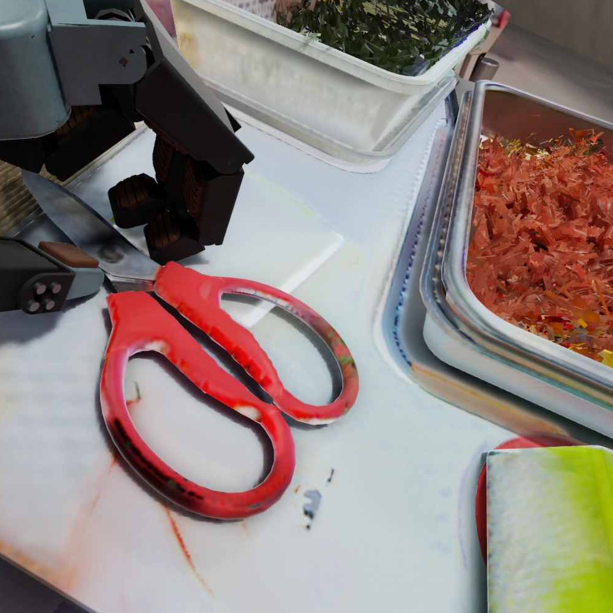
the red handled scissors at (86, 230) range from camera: 18.5 cm
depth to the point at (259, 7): 41.5 cm
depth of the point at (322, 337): 18.6 cm
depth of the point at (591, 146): 40.1 cm
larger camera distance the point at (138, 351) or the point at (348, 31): The point at (348, 31)
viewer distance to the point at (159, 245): 18.2 cm
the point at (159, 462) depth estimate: 12.7 cm
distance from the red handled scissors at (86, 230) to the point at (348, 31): 36.6 cm
